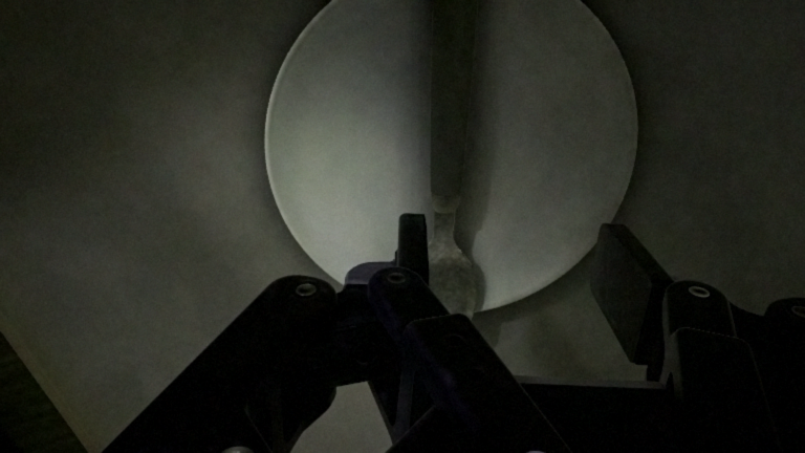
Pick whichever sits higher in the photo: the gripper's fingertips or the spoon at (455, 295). In the photo, the gripper's fingertips appear higher than the spoon at (455, 295).
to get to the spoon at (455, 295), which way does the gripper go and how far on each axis Looks like 9 millimeters left, 52 millimeters down and 58 millimeters forward.
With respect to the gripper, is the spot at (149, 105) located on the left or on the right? Going by the photo, left.
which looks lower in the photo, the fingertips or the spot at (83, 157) In the photo, the fingertips appear lower than the spot at (83, 157).
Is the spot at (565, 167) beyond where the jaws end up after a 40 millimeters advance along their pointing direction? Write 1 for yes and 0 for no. 1
